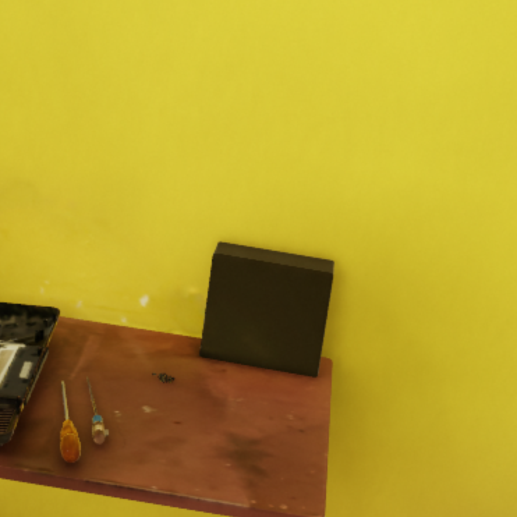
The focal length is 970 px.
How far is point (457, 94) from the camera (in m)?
1.386
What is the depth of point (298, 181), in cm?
146.0
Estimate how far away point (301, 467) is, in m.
1.224
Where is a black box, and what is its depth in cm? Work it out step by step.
Pixel: (248, 300)
Edge pixels: (206, 299), (325, 319)
Size in the image = sqrt((325 - 206)**2 + (319 - 299)**2) = 121 px
Physical size ~ 18.2 cm
Distance = focal length * physical size / size in the image = 970 * 18.2 / 121 = 145.9 cm
